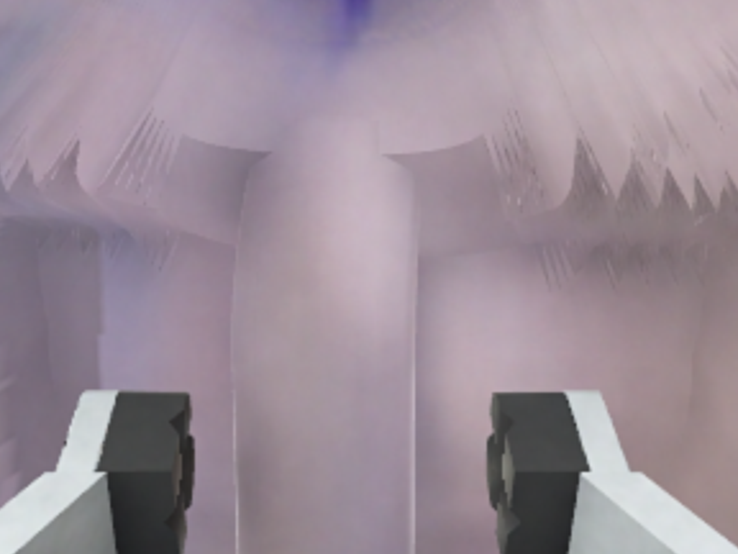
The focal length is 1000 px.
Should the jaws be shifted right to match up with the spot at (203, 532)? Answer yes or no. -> no
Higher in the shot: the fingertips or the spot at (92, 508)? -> In the shot, the fingertips appear higher than the spot at (92, 508).
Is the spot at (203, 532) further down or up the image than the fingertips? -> The spot at (203, 532) is further down in the image.
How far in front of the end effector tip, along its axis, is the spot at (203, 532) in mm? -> 26 millimeters ahead.
